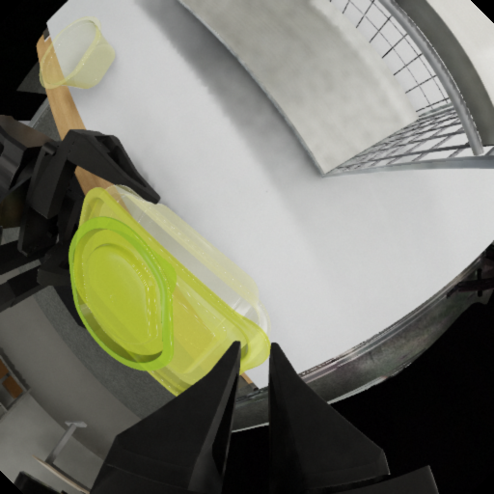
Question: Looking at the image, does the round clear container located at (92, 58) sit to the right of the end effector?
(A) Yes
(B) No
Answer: B

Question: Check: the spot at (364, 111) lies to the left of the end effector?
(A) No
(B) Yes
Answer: A

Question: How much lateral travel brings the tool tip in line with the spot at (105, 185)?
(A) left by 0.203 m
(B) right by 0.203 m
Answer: A

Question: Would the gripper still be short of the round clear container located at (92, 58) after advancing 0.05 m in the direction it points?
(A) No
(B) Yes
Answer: B

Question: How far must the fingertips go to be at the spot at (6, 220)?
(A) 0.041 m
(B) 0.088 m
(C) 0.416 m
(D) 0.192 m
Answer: D

